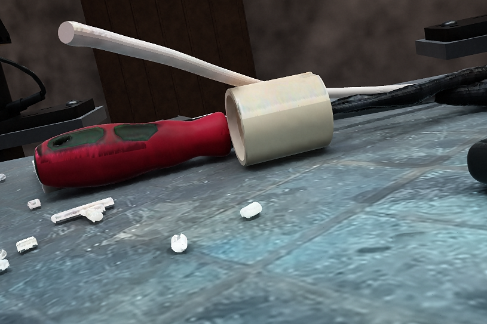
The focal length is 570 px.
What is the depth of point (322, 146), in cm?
24.9
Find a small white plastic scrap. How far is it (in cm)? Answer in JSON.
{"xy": [109, 201], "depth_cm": 23.3}
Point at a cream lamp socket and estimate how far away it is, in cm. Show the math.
Location: (268, 109)
Endpoints: (272, 79), (288, 155)
Span in the image = sqrt((288 - 272)^2 + (155 - 79)^2) = 78 px
True span ≈ 3.3 cm
Distance from the camera = focal length * true span / span in the image = 570 * 3.3 / 78 = 24.1 cm
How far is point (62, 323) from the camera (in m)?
0.141
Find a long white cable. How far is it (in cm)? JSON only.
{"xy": [97, 37], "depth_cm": 16.2}
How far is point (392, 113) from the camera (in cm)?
29.7
